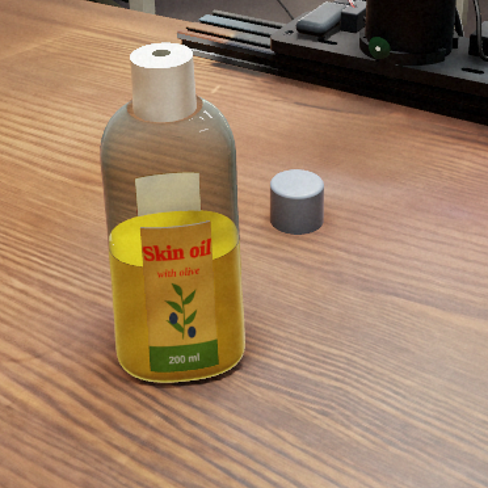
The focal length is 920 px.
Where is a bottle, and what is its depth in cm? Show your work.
Location: (151, 263)
Endpoints: (160, 43), (183, 381)
Size in the image = sqrt((183 - 160)**2 + (381 - 43)**2) = 339 px
Physical size ~ 15.9 cm
Distance from the camera = focal length * physical size / size in the image = 920 * 15.9 / 339 = 43.2 cm
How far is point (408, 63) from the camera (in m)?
0.647
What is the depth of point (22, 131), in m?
0.675
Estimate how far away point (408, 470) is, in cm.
38.4
